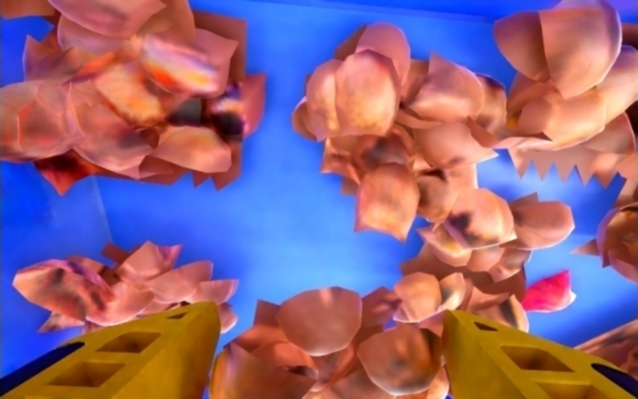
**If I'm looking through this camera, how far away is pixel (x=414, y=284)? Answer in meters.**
~0.136 metres

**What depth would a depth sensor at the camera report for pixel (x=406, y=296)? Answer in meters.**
~0.136 metres

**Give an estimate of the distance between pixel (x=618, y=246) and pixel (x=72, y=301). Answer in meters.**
~0.273 metres

